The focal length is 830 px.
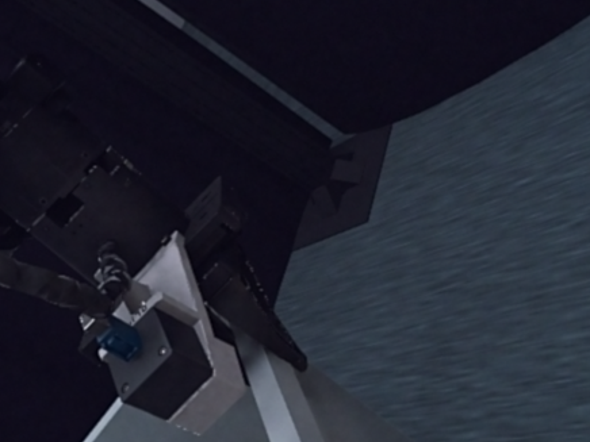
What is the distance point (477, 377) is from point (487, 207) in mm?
362

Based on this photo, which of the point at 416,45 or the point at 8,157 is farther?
the point at 416,45

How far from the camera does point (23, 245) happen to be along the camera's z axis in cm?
172.0

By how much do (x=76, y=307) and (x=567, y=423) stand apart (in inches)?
41.48

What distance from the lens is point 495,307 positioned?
1.439m

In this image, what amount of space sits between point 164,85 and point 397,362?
818mm

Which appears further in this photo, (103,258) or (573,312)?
(573,312)

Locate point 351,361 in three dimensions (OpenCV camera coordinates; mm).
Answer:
(115, 289, 1702)

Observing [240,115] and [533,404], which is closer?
[533,404]

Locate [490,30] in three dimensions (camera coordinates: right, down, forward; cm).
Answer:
(40.6, -39.6, 170.7)

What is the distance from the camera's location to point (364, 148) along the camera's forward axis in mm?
2112

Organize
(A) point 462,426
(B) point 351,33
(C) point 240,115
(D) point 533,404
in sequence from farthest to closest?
(C) point 240,115, (B) point 351,33, (A) point 462,426, (D) point 533,404

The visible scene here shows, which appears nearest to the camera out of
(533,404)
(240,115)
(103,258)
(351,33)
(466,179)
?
(103,258)

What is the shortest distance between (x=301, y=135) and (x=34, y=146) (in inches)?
65.97

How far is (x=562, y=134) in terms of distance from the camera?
1.528 meters

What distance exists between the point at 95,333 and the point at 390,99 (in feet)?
5.619

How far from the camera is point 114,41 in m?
1.792

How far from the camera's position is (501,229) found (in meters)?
1.532

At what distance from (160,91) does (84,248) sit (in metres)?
1.563

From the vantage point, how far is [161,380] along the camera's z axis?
0.318 m

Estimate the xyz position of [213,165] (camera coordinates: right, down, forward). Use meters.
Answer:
(-0.207, -0.140, 2.088)

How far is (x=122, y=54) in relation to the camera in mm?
1825

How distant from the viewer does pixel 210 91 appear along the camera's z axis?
6.245 feet
